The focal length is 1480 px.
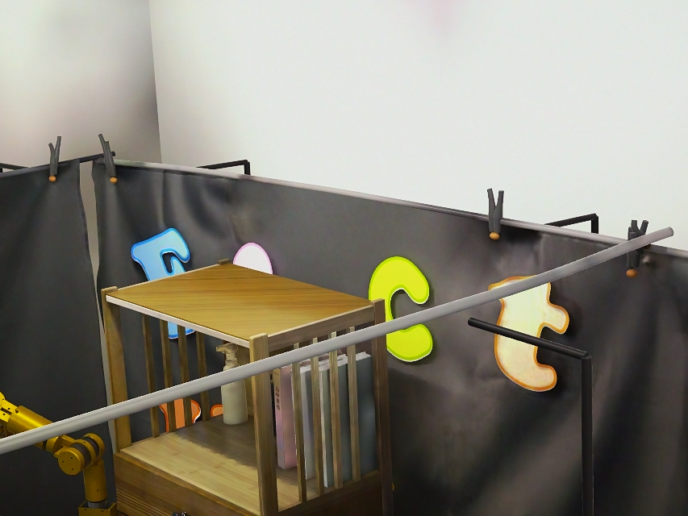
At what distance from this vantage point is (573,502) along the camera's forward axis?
3.11m

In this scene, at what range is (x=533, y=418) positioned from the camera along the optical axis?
3.14 metres

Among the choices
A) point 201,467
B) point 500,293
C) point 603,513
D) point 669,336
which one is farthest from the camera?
point 201,467

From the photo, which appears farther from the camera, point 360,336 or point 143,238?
point 143,238

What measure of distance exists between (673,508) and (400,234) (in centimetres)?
83.9

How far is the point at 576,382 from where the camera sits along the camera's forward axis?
304.1 cm

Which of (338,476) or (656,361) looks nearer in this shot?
(656,361)

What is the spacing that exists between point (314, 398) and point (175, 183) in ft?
3.22

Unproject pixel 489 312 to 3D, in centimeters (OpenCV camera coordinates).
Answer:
(31.1, 11.6, 315.6)

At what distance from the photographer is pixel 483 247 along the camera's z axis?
3.12 metres

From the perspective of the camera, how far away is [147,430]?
410.3 cm

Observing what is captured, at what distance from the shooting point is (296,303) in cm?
316.2

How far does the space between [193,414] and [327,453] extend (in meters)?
0.92

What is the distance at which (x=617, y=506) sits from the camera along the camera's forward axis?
303.5 cm

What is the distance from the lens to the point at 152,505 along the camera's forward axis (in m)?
3.32

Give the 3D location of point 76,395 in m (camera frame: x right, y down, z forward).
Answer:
(-0.728, 0.374, 4.015)

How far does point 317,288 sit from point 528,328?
0.49 m
